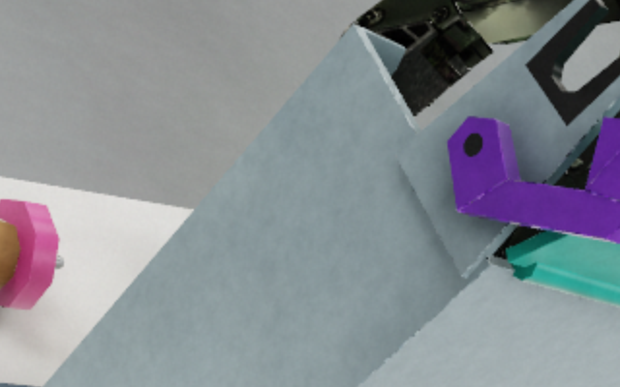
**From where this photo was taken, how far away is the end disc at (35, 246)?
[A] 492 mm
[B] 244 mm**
[A] 492 mm

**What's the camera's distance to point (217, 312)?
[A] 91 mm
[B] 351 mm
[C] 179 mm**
[B] 351 mm

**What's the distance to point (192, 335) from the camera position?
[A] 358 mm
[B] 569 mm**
[A] 358 mm

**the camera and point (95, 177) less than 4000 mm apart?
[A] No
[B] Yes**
[B] Yes

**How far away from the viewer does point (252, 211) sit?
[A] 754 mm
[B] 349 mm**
[B] 349 mm

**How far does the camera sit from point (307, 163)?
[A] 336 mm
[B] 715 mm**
[A] 336 mm

